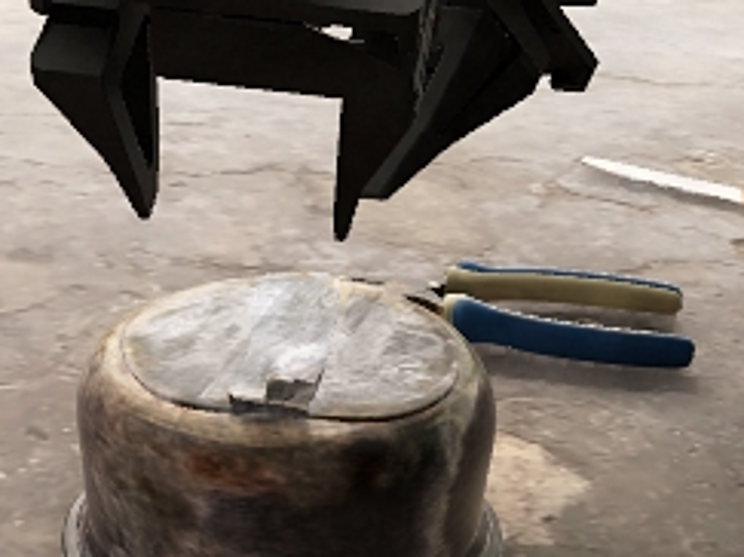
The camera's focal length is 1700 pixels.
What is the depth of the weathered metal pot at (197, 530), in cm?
59.7
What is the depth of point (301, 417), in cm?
56.4
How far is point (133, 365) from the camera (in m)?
0.58
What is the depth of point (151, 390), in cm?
57.1
